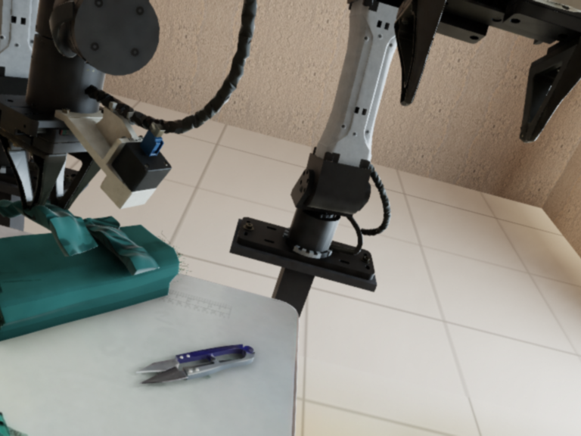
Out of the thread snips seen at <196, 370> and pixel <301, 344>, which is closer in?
the thread snips seen at <196, 370>
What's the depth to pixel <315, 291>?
roughly 186.9 centimetres
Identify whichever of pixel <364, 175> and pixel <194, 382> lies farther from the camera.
pixel <364, 175>
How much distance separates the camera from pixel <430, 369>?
roughly 167.7 centimetres
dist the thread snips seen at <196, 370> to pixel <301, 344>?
roughly 115.0 centimetres
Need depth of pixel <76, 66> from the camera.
roughly 39.9 centimetres
